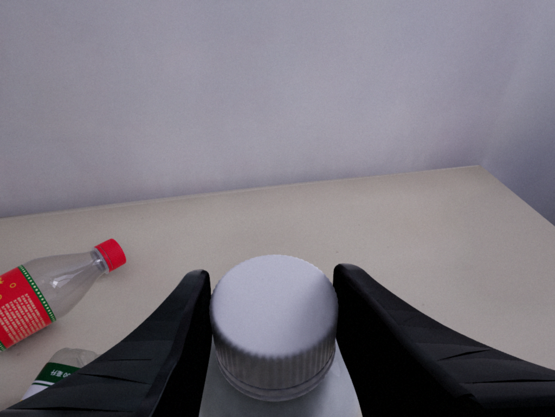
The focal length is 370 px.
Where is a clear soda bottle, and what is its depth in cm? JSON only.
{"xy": [40, 283], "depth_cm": 31.3}
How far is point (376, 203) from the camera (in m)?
0.533
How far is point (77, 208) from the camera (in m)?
0.468
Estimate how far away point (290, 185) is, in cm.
54.6
